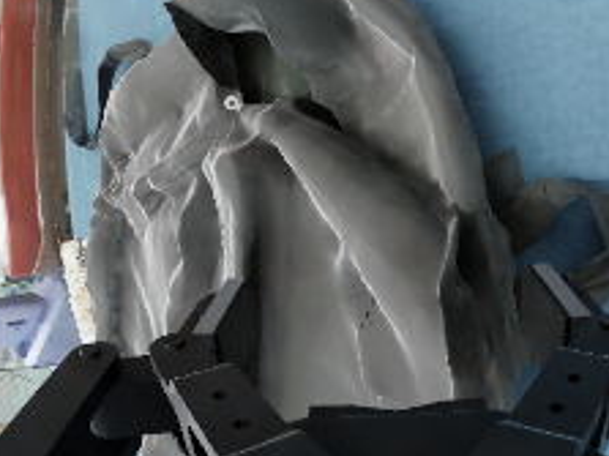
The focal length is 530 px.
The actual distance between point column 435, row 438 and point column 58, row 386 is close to 7.2 cm.
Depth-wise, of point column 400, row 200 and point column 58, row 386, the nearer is point column 58, row 386.
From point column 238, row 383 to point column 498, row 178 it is 17.2 cm.
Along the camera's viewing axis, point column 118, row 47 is 43.1 cm out.
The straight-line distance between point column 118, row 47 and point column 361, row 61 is 27.5 cm.
